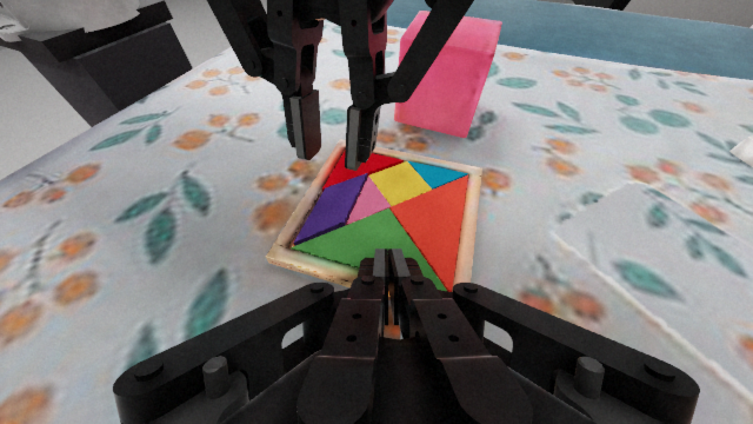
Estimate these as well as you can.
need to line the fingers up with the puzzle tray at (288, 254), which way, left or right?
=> Left
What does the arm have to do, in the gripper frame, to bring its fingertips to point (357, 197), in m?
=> Left by 0.020 m, up by 0.029 m, forward by 0.060 m
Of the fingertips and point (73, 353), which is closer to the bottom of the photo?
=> Point (73, 353)
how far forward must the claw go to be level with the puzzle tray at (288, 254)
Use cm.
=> Around 2.1 cm
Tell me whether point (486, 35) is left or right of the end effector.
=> Right
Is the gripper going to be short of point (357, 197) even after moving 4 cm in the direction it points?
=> Yes
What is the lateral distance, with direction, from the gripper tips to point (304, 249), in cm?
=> Left by 5.0 cm
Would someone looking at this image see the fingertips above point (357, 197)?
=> No
